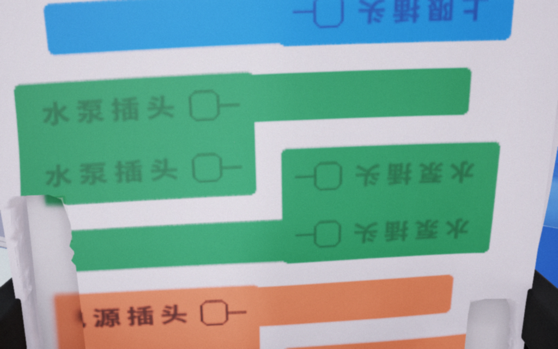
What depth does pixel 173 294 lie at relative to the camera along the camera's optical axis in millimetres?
101

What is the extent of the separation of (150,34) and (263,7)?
16 mm

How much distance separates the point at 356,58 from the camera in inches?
3.54

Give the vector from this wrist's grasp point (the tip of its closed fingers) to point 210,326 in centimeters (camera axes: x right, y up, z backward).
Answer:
(-1.1, -0.6, 2.0)

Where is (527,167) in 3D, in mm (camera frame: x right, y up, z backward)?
(38, 1, -96)

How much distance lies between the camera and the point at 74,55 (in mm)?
88

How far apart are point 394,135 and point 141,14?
0.04 m

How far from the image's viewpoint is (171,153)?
0.09 m

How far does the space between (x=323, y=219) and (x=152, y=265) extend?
0.092ft

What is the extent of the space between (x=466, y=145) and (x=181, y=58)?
44 mm

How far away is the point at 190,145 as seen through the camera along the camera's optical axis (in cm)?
9.3

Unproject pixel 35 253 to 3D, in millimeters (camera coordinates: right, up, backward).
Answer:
(-40, -13, -103)

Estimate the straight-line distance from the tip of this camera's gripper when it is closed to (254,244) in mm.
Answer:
26

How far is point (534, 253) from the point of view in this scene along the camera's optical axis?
4.01 inches

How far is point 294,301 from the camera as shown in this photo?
0.336 feet

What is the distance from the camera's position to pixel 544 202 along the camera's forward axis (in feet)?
0.33

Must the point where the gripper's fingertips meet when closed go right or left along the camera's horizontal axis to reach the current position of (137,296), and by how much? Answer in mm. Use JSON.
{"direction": "left", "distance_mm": 23}

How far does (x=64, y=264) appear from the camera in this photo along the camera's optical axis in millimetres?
103

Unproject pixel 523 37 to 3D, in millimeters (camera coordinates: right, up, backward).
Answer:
(35, 20, -90)

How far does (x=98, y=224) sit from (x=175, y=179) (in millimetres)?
14

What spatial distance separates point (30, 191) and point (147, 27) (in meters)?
0.03
